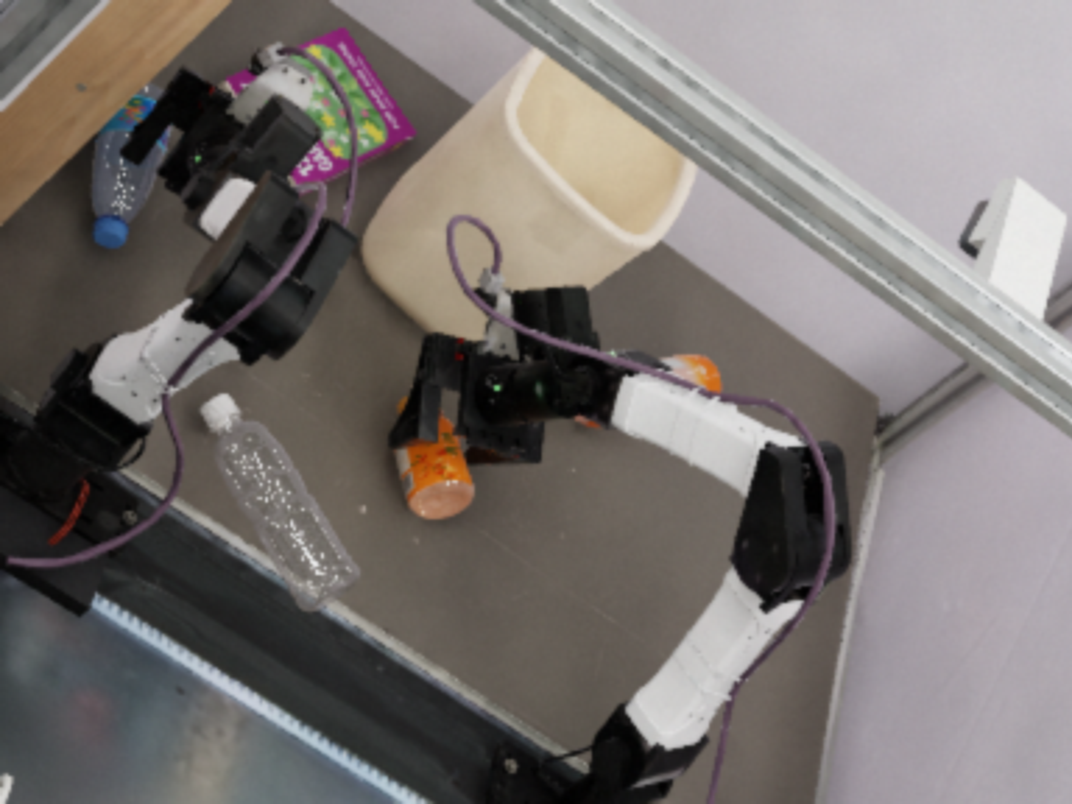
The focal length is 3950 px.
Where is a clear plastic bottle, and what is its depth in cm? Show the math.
Pixel: (249, 464)
Opposite edges: (222, 416), (336, 600)
Size in the image = sqrt((336 - 222)^2 + (600 - 416)^2) = 216 px
Real size ≈ 20.0 cm
Distance = focal length * real size / size in the image = 3950 * 20.0 / 216 = 365.7 cm
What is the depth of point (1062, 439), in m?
4.046
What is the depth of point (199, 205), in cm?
339.4
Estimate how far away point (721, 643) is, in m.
3.500
